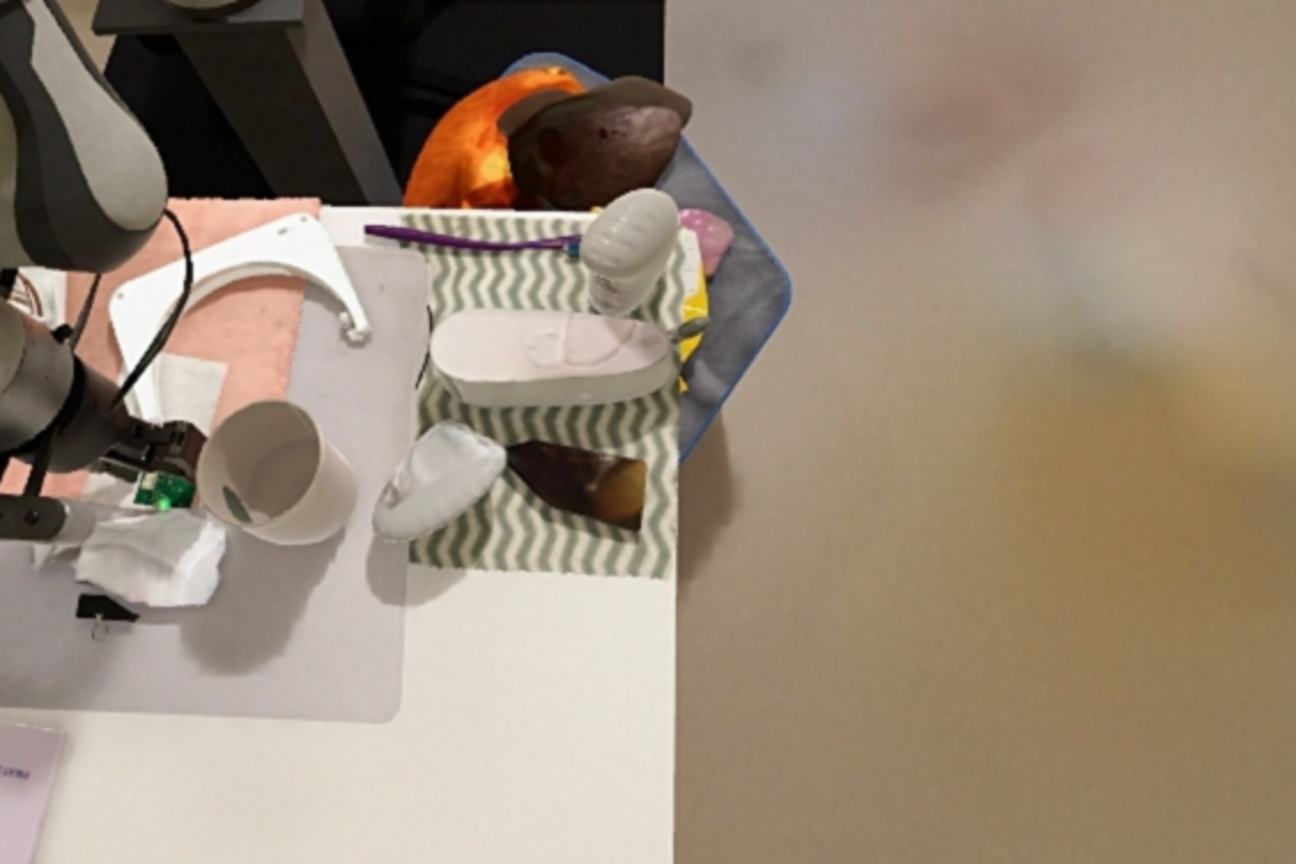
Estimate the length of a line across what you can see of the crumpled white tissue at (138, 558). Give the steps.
Physical size: about 15.6 cm
Edges: (29, 558), (220, 558)
Apparent size = 220 - 29 = 191 px
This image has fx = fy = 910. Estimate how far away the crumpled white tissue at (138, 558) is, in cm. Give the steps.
Distance from the camera = focal length * physical size / apparent size = 910 * 15.6 / 191 = 74.3 cm
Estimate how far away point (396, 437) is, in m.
0.760
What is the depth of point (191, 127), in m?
1.848
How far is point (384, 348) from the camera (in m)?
0.797
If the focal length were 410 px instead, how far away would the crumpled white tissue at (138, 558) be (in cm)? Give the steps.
Distance from the camera = focal length * physical size / apparent size = 410 * 15.6 / 191 = 33.5 cm
